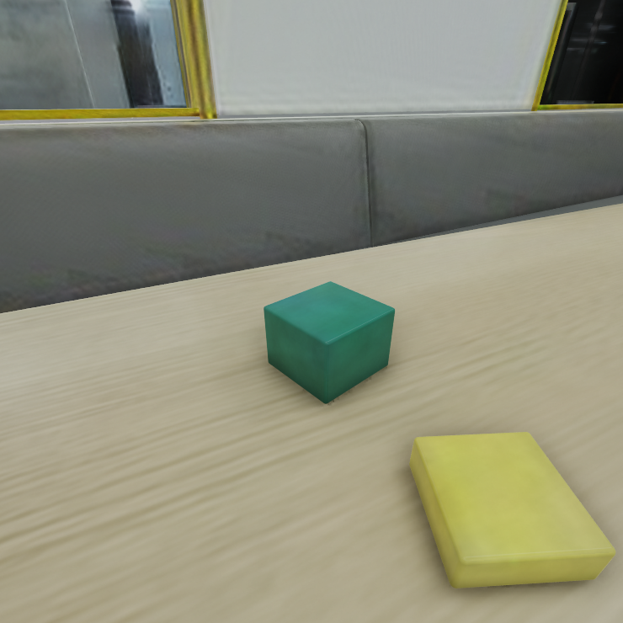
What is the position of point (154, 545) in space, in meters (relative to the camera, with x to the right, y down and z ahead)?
(-0.036, 0.054, 0.080)

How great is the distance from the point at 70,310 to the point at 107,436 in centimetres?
10.0

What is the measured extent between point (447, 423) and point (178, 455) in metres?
0.081

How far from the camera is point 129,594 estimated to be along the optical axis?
0.232 feet

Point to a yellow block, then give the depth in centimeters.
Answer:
(482, 487), 8.0 centimeters

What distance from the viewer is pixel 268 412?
118 mm

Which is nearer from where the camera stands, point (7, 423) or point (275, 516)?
point (275, 516)

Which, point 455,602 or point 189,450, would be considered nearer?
point 455,602

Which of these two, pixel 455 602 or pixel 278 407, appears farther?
pixel 278 407

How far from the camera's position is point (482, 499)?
0.078 meters

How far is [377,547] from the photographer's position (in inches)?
3.11

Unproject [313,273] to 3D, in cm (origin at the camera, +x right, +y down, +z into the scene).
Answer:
(0.1, -2.1, 22.1)

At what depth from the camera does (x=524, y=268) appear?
22.6cm

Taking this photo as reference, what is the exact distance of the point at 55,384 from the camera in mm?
131

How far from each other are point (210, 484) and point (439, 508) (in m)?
0.057

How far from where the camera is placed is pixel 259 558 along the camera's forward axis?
0.253 feet

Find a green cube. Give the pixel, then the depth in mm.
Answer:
(316, 349), 114 mm

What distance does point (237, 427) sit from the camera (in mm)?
112
